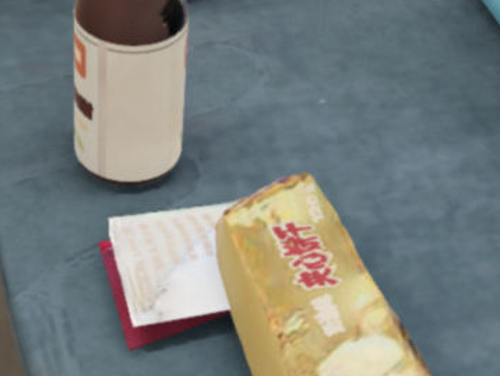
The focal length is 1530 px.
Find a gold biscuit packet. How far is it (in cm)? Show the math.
Location: (293, 266)
Opposite edges: (245, 355), (390, 308)
Apparent size = √((390 − 245)² + (355 − 308)²) = 152 px
Real size ≈ 8.6 cm
Distance from the camera = focal length × real size / apparent size = 1530 × 8.6 / 152 = 86.6 cm
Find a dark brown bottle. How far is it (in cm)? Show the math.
Location: (147, 144)
Opposite edges: (74, 66), (185, 66)
Apparent size = 185 − 74 = 111 px
Real size ≈ 6.8 cm
Distance from the camera = focal length × real size / apparent size = 1530 × 6.8 / 111 = 93.7 cm
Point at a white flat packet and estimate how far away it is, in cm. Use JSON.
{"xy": [147, 291], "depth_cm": 88.8}
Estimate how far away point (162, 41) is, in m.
0.91
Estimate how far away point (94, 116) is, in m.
0.95
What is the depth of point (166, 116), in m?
0.95
